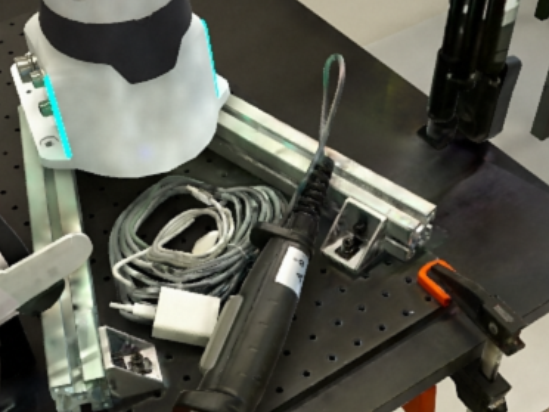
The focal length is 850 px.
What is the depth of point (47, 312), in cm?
64.1
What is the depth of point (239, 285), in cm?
71.0
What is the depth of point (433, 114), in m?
0.787
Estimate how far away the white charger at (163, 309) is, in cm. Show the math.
True size ≈ 4.0 cm
Edge pixels: (158, 338), (168, 288)
Apparent size = √((168 − 158)² + (338 − 288)²) = 51 px
Depth = focal length × true size ÷ apparent size = 850 × 4.0 ÷ 51 = 66.7 cm
